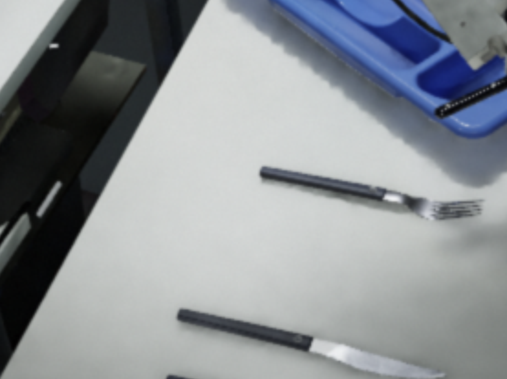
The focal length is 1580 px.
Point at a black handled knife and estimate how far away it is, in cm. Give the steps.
Position in the image: (388, 368)
Edge pixels: (179, 310), (432, 378)
Size in pixels = √((432 - 179)² + (378 - 310)²) = 262 px
Physical size ≈ 20.9 cm
Distance from the camera = focal length × physical size / size in pixels = 1580 × 20.9 / 262 = 126.0 cm
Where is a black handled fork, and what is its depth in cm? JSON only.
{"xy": [414, 204], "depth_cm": 135.4}
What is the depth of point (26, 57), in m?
1.519
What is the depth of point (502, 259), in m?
1.307
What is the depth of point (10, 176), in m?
2.002
